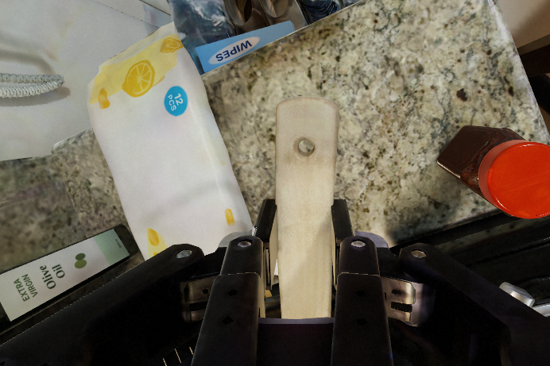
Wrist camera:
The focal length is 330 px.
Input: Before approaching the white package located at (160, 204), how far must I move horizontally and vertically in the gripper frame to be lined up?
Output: left by 0.172 m; down by 0.087 m
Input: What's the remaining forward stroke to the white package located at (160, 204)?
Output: ~0.209 m
